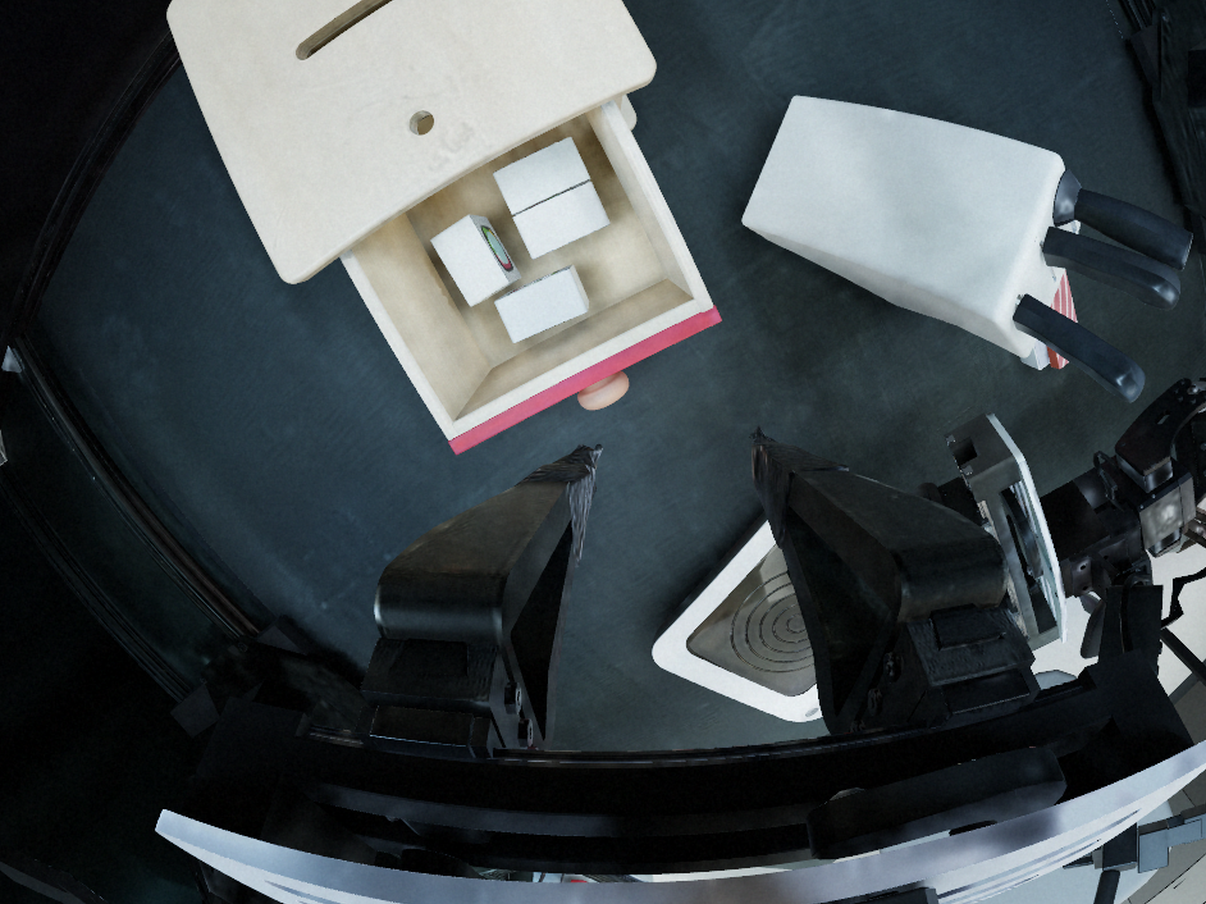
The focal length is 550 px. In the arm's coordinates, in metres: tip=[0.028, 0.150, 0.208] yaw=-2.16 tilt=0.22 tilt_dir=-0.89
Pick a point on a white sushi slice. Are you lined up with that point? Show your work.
White sushi slice: pixel (567, 210)
Spot straight below the gripper: (639, 340)
Offset right in the picture ≈ -0.031 m
Offset up in the picture ≈ 0.070 m
Picture right, in the arm's axes = (cos(yaw), sin(yaw)) = (cos(-2.16), sin(-2.16)) = (-0.556, -0.831)
Picture up, in the arm's axes = (-sin(yaw), cos(yaw)) = (0.831, -0.556)
Move = offset right × picture right + offset up × picture up = -0.031 × (-0.556, -0.831) + 0.070 × (0.831, -0.556) = (0.075, -0.013) m
New position = tip + move = (0.028, 0.150) + (0.075, -0.013) = (0.103, 0.137) m
Distance to move = √(0.075² + (-0.013)²) = 0.076 m
Lined up (within 0.02 m)? 0.076 ≥ 0.02, so no
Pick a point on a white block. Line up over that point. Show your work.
White block: pixel (867, 217)
Spot straight below the gripper: (639, 340)
Offset right in the picture ≈ 0.091 m
Offset up in the picture ≈ 0.067 m
Picture right, in the arm's axes = (cos(yaw), sin(yaw)) = (cos(-2.16), sin(-2.16)) = (-0.556, -0.831)
Picture up, in the arm's axes = (-sin(yaw), cos(yaw)) = (0.831, -0.556)
Move = offset right × picture right + offset up × picture up = 0.091 × (-0.556, -0.831) + 0.067 × (0.831, -0.556) = (0.005, -0.113) m
New position = tip + move = (0.028, 0.150) + (0.005, -0.113) = (0.033, 0.037) m
Distance to move = √(0.005² + (-0.113)²) = 0.113 m
Lined up before moving (within 0.02 m)? 0.113 ≥ 0.02, so no
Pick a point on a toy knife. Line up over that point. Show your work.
Toy knife: pixel (1049, 324)
Spot straight below the gripper: (639, 340)
Offset right in the picture ≈ 0.136 m
Offset up in the picture ≈ 0.036 m
Picture right, in the arm's axes = (cos(yaw), sin(yaw)) = (cos(-2.16), sin(-2.16)) = (-0.556, -0.831)
Picture up, in the arm's axes = (-sin(yaw), cos(yaw)) = (0.831, -0.556)
Move = offset right × picture right + offset up × picture up = 0.136 × (-0.556, -0.831) + 0.036 × (0.831, -0.556) = (-0.046, -0.133) m
New position = tip + move = (0.028, 0.150) + (-0.046, -0.133) = (-0.018, 0.017) m
Distance to move = √((-0.046)² + (-0.133)²) = 0.141 m
Lined up before moving (within 0.02 m)? 0.141 ≥ 0.02, so no
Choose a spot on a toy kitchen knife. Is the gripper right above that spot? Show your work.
Toy kitchen knife: pixel (1123, 266)
Spot straight below the gripper: (639, 340)
Offset right in the picture ≈ 0.157 m
Offset up in the picture ≈ 0.062 m
Picture right, in the arm's axes = (cos(yaw), sin(yaw)) = (cos(-2.16), sin(-2.16)) = (-0.556, -0.831)
Picture up, in the arm's axes = (-sin(yaw), cos(yaw)) = (0.831, -0.556)
Move = offset right × picture right + offset up × picture up = 0.157 × (-0.556, -0.831) + 0.062 × (0.831, -0.556) = (-0.036, -0.165) m
New position = tip + move = (0.028, 0.150) + (-0.036, -0.165) = (-0.008, -0.015) m
Distance to move = √((-0.036)² + (-0.165)²) = 0.169 m
Lined up (within 0.02 m)? 0.169 ≥ 0.02, so no
